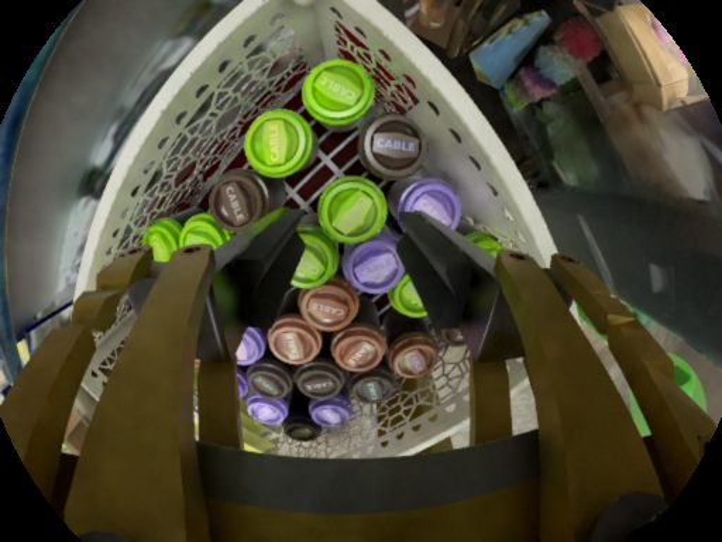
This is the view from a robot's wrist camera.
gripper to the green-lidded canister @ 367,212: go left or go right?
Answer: Right
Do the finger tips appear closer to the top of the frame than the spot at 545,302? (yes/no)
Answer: Yes
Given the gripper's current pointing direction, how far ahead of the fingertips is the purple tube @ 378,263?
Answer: 5.9 cm
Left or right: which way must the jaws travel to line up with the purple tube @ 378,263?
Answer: Right
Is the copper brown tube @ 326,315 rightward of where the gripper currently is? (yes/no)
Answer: No
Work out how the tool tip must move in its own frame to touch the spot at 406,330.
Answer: 5.3 cm to the right, 12.2 cm down, 8.0 cm forward
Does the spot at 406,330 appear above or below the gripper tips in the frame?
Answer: Below
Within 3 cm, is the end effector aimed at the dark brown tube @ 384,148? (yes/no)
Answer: No
